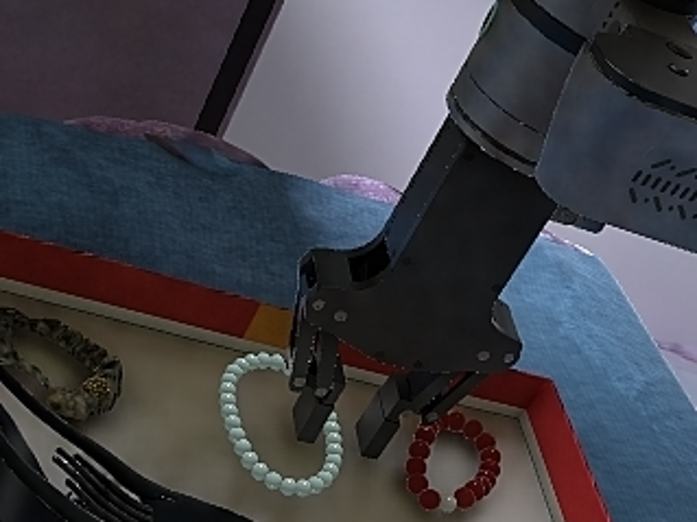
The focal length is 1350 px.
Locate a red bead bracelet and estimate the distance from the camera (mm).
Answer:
[470,490], 538 mm

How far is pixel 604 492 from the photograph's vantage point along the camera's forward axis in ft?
1.989

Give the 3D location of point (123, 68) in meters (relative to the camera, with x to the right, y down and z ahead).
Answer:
(-0.130, -0.110, 0.786)

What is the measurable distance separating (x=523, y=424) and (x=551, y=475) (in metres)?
0.038

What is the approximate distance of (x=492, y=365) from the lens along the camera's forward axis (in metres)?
0.514

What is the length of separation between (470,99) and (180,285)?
6.09 inches

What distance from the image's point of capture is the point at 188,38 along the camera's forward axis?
2.578 feet

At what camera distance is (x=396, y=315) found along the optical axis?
0.492m

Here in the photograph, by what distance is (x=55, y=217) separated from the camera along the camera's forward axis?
1.916 ft

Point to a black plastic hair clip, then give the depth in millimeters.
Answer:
(29,512), 425 millimeters

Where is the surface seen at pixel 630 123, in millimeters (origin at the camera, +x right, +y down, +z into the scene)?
(70, -34, 348)

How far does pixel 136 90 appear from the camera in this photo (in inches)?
31.41

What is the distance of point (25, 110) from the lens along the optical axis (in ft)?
2.575

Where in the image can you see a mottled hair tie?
[97, 392]

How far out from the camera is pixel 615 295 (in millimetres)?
761

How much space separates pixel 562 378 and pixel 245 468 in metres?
0.213
